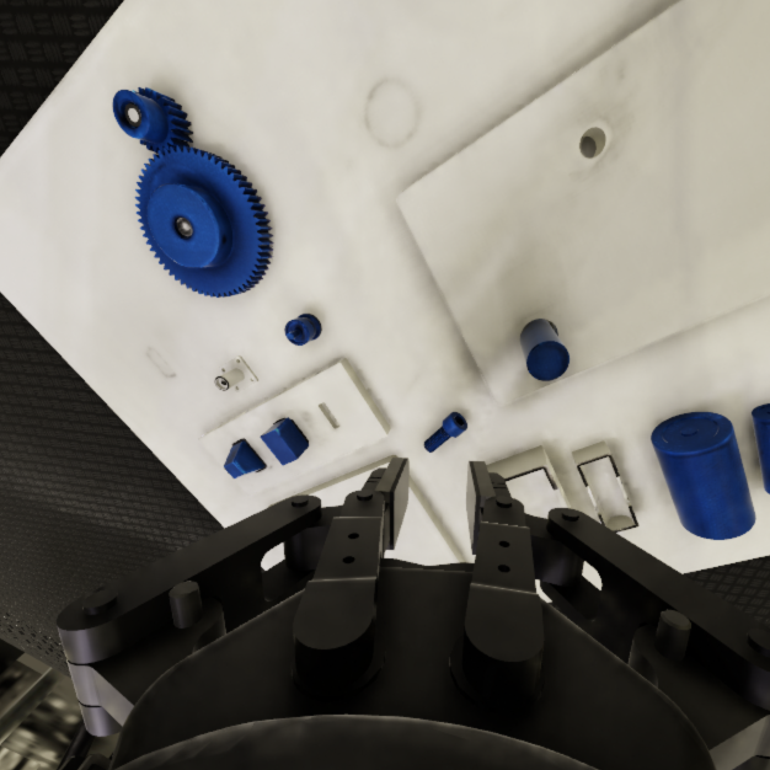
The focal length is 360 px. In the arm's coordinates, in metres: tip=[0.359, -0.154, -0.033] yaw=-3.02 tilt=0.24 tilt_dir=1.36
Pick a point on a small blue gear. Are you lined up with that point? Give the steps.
Small blue gear: pixel (170, 127)
Going straight down, the gripper lands at: (449, 427)
Offset right in the picture ~ -0.124 m
Offset up in the picture ~ 0.131 m
Picture right, in the arm's axes = (cos(yaw), sin(yaw)) = (cos(-3.02), sin(-3.02)) = (-0.993, -0.121)
Picture up, in the arm's axes = (-sin(yaw), cos(yaw)) = (0.121, -0.993)
Move = offset right * picture right + offset up * picture up = -0.124 * (-0.993, -0.121) + 0.131 * (0.121, -0.993) = (0.139, -0.115) m
New position = tip + move = (0.359, -0.154) + (0.139, -0.115) = (0.498, -0.269) m
Distance to move = sqrt(0.139**2 + (-0.115)**2) = 0.180 m
Lined up (within 0.02 m)? 0.180 >= 0.02, so no
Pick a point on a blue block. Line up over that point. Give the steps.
Blue block: pixel (289, 447)
Going straight down, the gripper lands at: (449, 427)
Offset right in the picture ~ -0.090 m
Offset up in the picture ~ -0.015 m
Picture right, in the arm's axes = (cos(yaw), sin(yaw)) = (cos(-3.02), sin(-3.02)) = (-0.993, -0.121)
Picture up, in the arm's axes = (-sin(yaw), cos(yaw)) = (0.121, -0.993)
Move = offset right * picture right + offset up * picture up = -0.090 * (-0.993, -0.121) + (-0.015) * (0.121, -0.993) = (0.088, 0.026) m
New position = tip + move = (0.359, -0.154) + (0.088, 0.026) = (0.447, -0.128) m
Distance to move = sqrt(0.088**2 + 0.026**2) = 0.092 m
Lined up already (within 0.02 m)? 0.092 >= 0.02, so no
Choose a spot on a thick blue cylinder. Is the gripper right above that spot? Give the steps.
Thick blue cylinder: pixel (717, 490)
Going straight down, the gripper lands at: (449, 427)
Offset right in the picture ~ 0.129 m
Offset up in the picture ~ -0.010 m
Picture right, in the arm's axes = (cos(yaw), sin(yaw)) = (cos(-3.02), sin(-3.02)) = (-0.993, -0.121)
Picture up, in the arm's axes = (-sin(yaw), cos(yaw)) = (0.121, -0.993)
Move = offset right * picture right + offset up * picture up = 0.129 * (-0.993, -0.121) + (-0.010) * (0.121, -0.993) = (-0.129, -0.006) m
New position = tip + move = (0.359, -0.154) + (-0.129, -0.006) = (0.230, -0.160) m
Distance to move = sqrt((-0.129)**2 + (-0.006)**2) = 0.129 m
Lined up (within 0.02 m)? 0.129 >= 0.02, so no
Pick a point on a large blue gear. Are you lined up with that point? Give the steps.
Large blue gear: pixel (198, 180)
Going straight down, the gripper lands at: (449, 427)
Offset right in the picture ~ -0.117 m
Offset up in the picture ~ 0.113 m
Picture right, in the arm's axes = (cos(yaw), sin(yaw)) = (cos(-3.02), sin(-3.02)) = (-0.993, -0.121)
Picture up, in the arm's axes = (-sin(yaw), cos(yaw)) = (0.121, -0.993)
Move = offset right * picture right + offset up * picture up = -0.117 * (-0.993, -0.121) + 0.113 * (0.121, -0.993) = (0.130, -0.098) m
New position = tip + move = (0.359, -0.154) + (0.130, -0.098) = (0.489, -0.252) m
Distance to move = sqrt(0.130**2 + (-0.098)**2) = 0.163 m
Lined up (within 0.02 m)? 0.163 >= 0.02, so no
